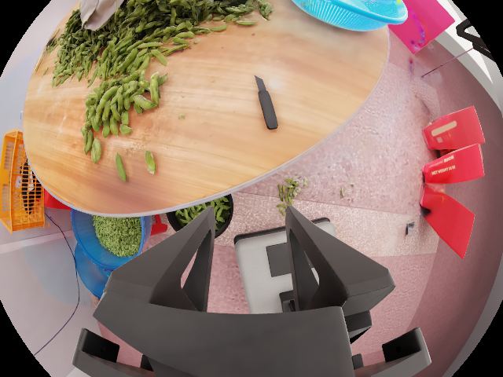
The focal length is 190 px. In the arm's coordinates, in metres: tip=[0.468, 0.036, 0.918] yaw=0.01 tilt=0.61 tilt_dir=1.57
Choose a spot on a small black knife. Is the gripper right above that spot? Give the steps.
Small black knife: at (269, 117)
Spot straight below the gripper: (250, 193)
Error right in the picture ≈ 0.025 m
Error up in the picture ≈ 0.111 m
Picture right, in the arm's axes = (cos(yaw), sin(yaw)) = (cos(0.01), sin(0.01)) = (1.000, 0.010)
Picture up, in the arm's axes = (-sin(yaw), cos(yaw)) = (-0.010, 1.000)
Move = error right × picture right + error up × picture up = 0.025 × (1.000, 0.010) + 0.111 × (-0.010, 1.000) = (0.024, 0.111) m
Goal = tip + move = (0.468, 0.036) + (0.024, 0.111) = (0.492, 0.147) m
Distance to move = √(0.024² + 0.111²) = 0.114 m
Lined up (within 0.02 m)? 0.114 ≥ 0.02, so no
